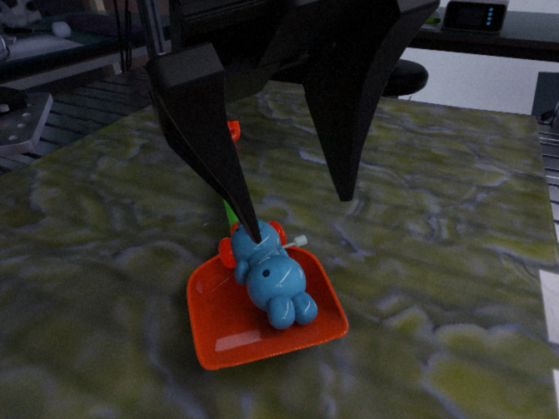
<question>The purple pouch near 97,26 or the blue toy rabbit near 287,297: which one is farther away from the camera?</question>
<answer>The purple pouch</answer>
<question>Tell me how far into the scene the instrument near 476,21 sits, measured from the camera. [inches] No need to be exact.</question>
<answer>44 inches</answer>
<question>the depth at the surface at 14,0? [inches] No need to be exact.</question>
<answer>50 inches</answer>
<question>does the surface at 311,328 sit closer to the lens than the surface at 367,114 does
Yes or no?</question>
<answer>No</answer>
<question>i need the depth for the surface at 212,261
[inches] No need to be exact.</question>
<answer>12 inches</answer>
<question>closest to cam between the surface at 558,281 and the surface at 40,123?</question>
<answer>The surface at 558,281</answer>
